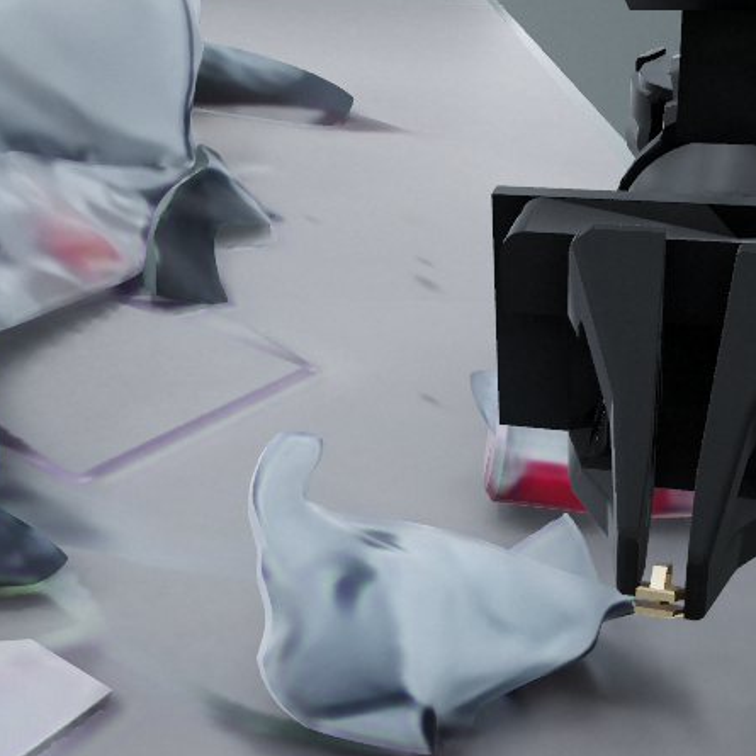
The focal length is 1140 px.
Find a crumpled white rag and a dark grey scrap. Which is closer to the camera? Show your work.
Crumpled white rag: at (389, 677), depth ≈ 28.7 cm
Dark grey scrap: at (276, 95), depth ≈ 111.9 cm
Comparison: 28.7 < 111.9
Closer to the camera: crumpled white rag
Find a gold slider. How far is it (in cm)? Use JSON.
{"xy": [660, 593], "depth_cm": 19.6}
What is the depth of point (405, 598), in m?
0.288
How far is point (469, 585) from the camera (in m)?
0.307
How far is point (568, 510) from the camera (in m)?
0.411
